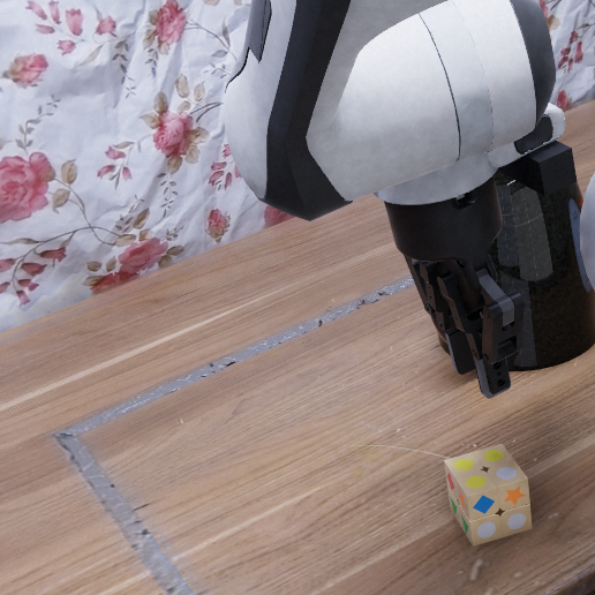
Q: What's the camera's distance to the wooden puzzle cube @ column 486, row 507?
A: 84.3 centimeters
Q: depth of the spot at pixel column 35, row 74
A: 117.8 centimeters
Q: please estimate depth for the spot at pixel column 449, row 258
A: 73.5 centimeters
